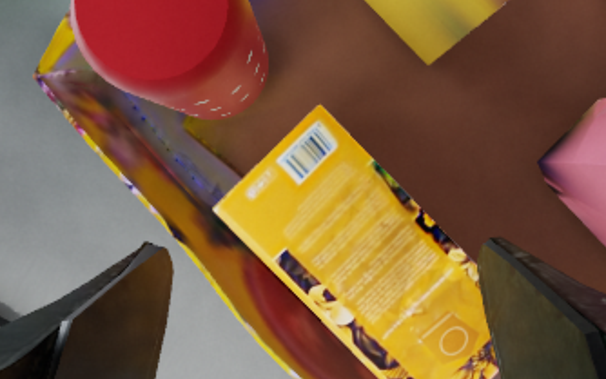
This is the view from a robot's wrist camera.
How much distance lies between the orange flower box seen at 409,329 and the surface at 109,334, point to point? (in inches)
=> approx. 6.2 in
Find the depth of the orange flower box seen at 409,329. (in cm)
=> approx. 24.6 cm
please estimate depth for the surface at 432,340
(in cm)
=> approx. 24.6 cm
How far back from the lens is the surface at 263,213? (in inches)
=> approx. 9.6 in
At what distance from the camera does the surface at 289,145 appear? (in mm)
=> approx. 243 mm
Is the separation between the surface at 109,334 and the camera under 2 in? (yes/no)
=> no
